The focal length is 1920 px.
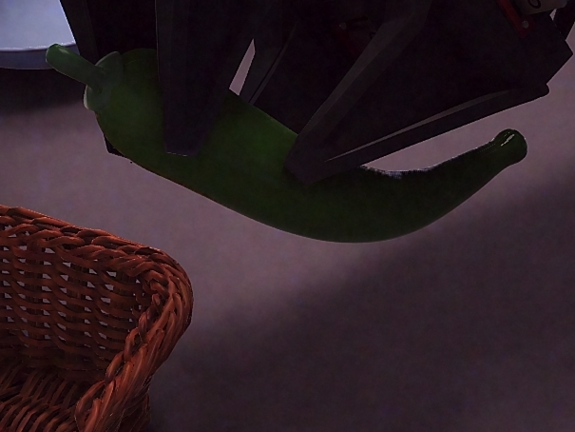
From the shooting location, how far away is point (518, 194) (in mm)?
790

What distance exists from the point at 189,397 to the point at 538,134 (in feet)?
0.631

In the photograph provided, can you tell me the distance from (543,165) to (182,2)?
0.288m

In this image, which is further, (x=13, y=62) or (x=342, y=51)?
(x=13, y=62)

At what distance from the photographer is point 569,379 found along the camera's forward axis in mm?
708

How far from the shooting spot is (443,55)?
0.608 m

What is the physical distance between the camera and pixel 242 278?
0.786 m

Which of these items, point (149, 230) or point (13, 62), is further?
point (13, 62)

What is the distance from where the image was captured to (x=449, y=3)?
59.8 centimetres

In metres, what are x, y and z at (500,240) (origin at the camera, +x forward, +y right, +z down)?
(0.772, 0.085, 0.010)

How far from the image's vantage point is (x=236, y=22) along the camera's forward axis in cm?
56.8

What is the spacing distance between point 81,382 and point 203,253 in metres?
0.091

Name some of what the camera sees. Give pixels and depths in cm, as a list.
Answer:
- green vegetable [245, 151]: 57.7 cm

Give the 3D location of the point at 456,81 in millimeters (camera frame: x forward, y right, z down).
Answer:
(610, 53, -43)

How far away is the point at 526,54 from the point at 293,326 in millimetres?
201

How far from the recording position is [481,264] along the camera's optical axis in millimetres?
764

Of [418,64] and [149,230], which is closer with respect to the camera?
[418,64]

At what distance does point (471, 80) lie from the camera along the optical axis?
613 millimetres
